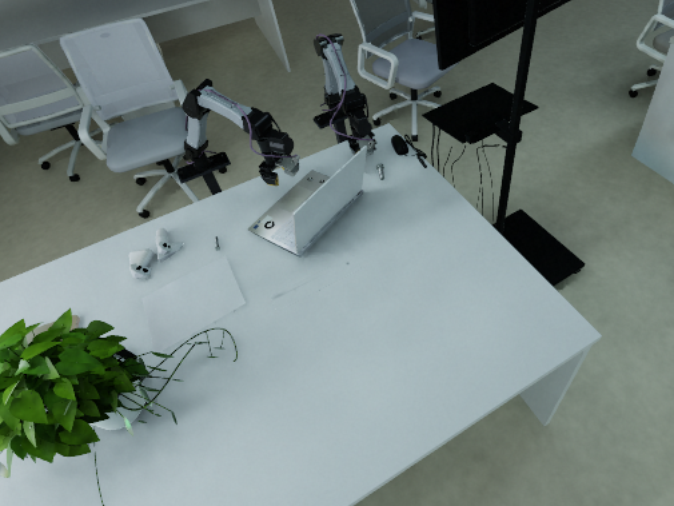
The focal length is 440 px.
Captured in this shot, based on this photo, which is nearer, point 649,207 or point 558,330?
point 558,330

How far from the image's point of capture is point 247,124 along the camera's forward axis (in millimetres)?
1455

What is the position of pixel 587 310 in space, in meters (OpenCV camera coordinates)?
(1.184, 0.268, 1.997)

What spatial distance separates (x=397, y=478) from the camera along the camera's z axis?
176.6cm

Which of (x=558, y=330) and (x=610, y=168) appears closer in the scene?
(x=558, y=330)

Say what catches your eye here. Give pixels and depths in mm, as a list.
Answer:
- chair (132, 84): 2661 mm
- open laptop (310, 210): 1379 mm
- white flat rectangular sheet (184, 301): 1504 mm
- green plant (88, 370): 1066 mm

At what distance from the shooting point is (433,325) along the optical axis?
128.9cm

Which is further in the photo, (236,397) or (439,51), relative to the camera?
(236,397)

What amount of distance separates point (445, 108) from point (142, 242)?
1.244m

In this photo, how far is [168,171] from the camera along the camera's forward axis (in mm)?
2909

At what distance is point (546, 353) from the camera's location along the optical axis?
1.175 metres

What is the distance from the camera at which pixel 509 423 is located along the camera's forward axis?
1791mm

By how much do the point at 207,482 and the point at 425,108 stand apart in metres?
2.738

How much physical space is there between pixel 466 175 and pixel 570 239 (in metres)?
0.735

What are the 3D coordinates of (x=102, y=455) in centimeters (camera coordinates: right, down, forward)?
(-58.3, 50.2, 125.6)

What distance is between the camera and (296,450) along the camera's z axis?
1.163m

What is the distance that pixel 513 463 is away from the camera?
1708 mm

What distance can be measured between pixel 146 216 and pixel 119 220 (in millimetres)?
183
